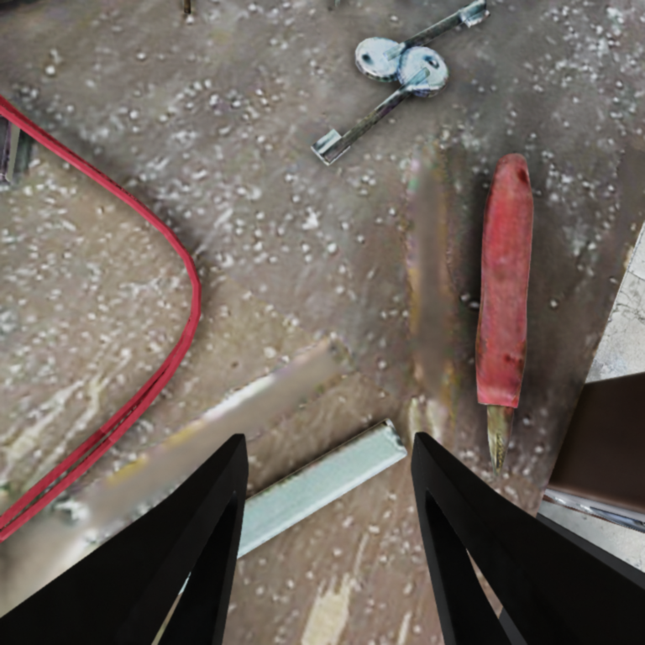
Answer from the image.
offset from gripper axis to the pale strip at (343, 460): right by 6 millimeters, down by 35 millimeters
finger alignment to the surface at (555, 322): right by 107 millimeters, up by 1 millimeter
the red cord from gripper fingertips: 76 millimeters
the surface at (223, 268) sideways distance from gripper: left by 44 millimeters
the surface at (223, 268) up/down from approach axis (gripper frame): up by 28 millimeters
